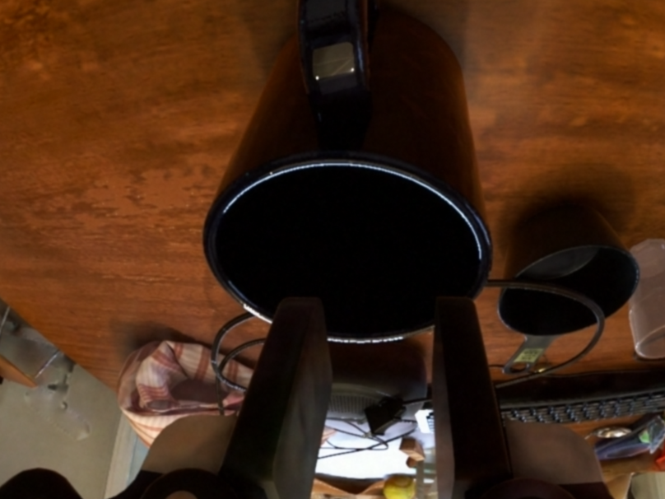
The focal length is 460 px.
I'd like the distance from the camera to the black mug at pixel x=379, y=233. Tell me briefly.
That's 185 mm.
What's the camera depth reading for the point at x=632, y=151? Tell me briefly.
Around 188 mm.
At what distance from the camera does the point at x=269, y=394 appear? Tell me briefly.
57 mm from the camera.
Depth-wise, which is further back, the black cable at pixel x=525, y=282 or the point at x=393, y=335? Tell me briefly.
I think the black cable at pixel x=525, y=282.
Under 100 mm from the camera, the translucent small cup at pixel x=657, y=311? (yes/no)
no
